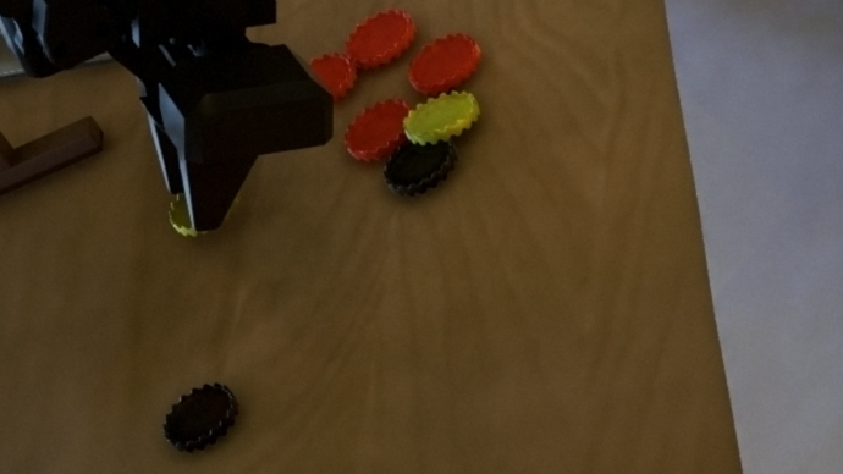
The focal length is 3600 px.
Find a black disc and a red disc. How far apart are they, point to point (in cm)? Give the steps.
Black disc: pixel (196, 426), depth ≈ 143.2 cm
Red disc: pixel (379, 123), depth ≈ 152.1 cm
Difference in the image plane ≈ 14.3 cm
Depth difference = 152.1 − 143.2 = 8.9 cm
Total distance = √(difference in the image plane² + depth difference²) = √(14.3² + 8.9²) = 16.8 cm
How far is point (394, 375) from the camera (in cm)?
140.4
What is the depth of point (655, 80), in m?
1.459
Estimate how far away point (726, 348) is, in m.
1.319
